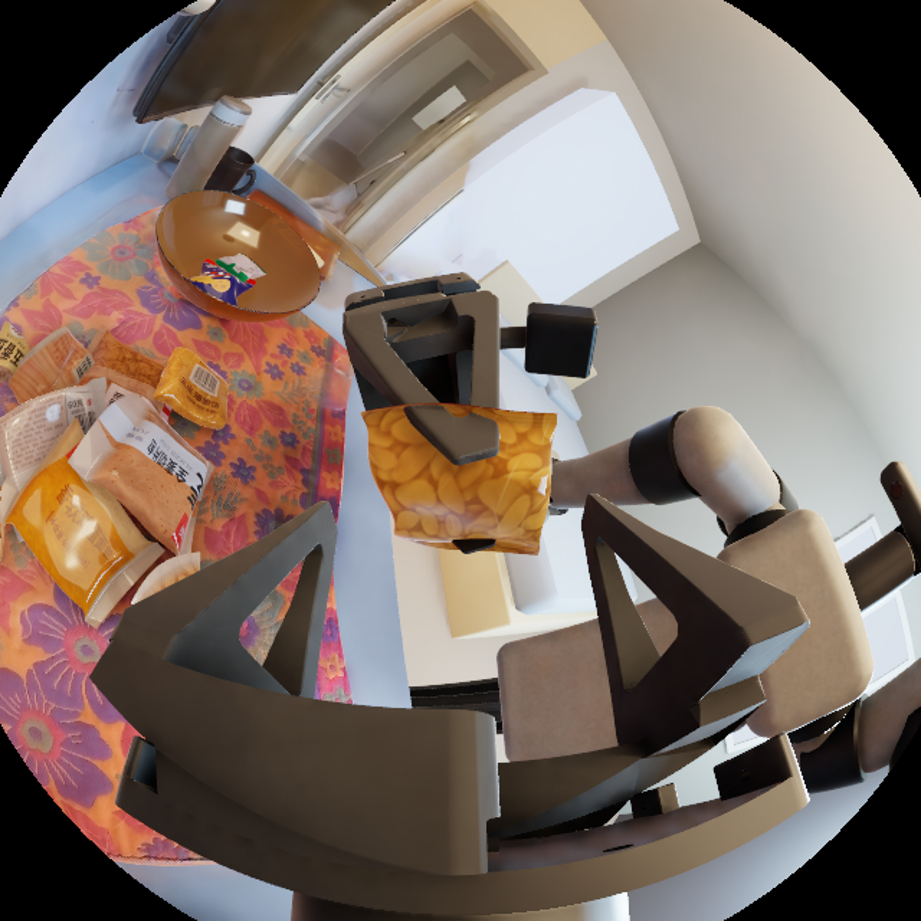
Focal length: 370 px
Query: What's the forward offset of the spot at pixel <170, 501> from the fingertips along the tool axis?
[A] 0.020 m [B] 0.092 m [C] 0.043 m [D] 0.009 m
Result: B
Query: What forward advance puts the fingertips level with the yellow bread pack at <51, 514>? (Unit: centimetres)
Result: 1.1 cm
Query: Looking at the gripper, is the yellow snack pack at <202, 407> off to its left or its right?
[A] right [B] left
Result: B
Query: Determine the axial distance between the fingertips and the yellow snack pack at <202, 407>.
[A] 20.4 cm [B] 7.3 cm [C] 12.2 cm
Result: A
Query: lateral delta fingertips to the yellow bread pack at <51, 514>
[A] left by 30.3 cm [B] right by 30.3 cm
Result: A
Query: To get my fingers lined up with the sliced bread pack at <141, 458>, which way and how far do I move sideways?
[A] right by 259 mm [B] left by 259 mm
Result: B
